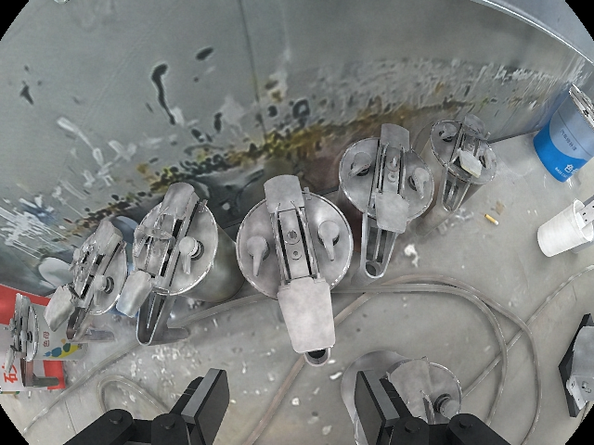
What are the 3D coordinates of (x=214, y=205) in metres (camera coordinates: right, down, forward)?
(-0.118, -0.025, 0.331)

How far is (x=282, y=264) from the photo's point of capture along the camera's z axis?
20.3cm

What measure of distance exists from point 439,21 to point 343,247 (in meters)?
0.259

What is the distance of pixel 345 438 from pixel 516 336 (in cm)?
33.7

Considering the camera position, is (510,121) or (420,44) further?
(510,121)

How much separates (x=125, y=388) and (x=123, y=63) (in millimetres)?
482

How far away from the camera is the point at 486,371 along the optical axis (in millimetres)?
251

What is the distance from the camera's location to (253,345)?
1.028 ft

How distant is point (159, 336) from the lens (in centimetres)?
20.7

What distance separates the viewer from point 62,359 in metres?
0.245

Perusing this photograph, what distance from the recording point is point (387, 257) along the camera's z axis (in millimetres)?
220

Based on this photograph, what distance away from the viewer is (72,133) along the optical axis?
0.137 m

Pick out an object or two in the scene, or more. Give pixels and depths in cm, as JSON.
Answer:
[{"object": "big blue can", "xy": [554, 151], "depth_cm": 35.4}, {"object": "grey paint can", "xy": [393, 171], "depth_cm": 23.5}, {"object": "air hose", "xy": [393, 285], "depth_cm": 31.6}]

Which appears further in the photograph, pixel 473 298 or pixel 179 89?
pixel 473 298

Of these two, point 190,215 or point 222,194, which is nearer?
point 190,215

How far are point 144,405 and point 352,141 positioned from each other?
1.787 ft

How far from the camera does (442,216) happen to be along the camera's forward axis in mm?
242

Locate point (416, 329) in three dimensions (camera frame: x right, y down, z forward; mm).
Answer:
(179, 161, 305)
